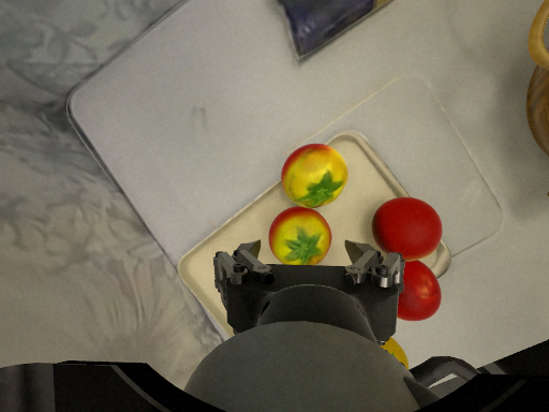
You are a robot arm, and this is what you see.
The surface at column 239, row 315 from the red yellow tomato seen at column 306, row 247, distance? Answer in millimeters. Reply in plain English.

Roughly 134mm in a straight line.

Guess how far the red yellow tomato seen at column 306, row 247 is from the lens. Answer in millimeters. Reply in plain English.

I'd estimate 236mm.

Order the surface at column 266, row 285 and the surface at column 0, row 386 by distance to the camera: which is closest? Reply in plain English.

That's the surface at column 0, row 386.

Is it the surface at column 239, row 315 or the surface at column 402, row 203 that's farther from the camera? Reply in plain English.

Probably the surface at column 402, row 203.

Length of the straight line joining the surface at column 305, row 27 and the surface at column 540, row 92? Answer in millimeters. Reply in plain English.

246mm or so.

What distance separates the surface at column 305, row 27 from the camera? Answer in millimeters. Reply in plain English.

Somewhere near 243mm.

